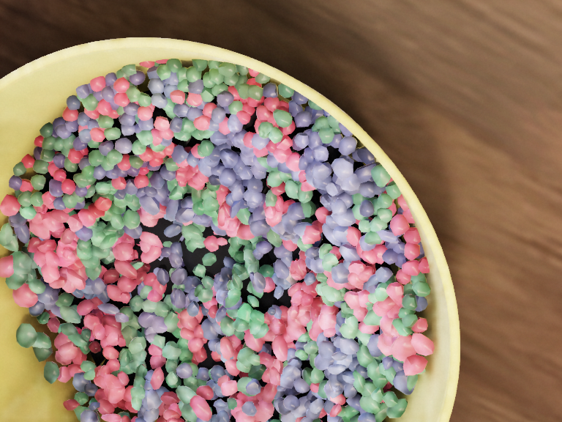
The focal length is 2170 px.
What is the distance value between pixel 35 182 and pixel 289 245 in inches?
3.24

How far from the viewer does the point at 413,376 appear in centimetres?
66.0

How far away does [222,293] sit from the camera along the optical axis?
0.69 meters

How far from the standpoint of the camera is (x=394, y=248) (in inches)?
25.54

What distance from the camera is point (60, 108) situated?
67.4 centimetres

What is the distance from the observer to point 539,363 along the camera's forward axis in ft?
2.27

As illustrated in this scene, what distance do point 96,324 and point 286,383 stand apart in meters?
0.07

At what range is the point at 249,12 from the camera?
2.217 feet

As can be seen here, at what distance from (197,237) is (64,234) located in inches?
1.66

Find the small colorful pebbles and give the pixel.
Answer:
[236, 97]

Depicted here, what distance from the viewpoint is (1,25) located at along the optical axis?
70.2 cm

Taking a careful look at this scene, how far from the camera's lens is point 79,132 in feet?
2.20

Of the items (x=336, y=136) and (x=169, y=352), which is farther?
(x=169, y=352)

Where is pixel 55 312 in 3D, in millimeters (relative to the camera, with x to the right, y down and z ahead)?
(-74, 33, 708)

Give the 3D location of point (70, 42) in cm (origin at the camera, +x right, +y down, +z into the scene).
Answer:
(-6.8, -5.4, 69.7)

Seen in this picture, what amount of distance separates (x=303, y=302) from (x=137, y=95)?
0.270 ft

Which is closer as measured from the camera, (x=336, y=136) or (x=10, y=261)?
(x=336, y=136)
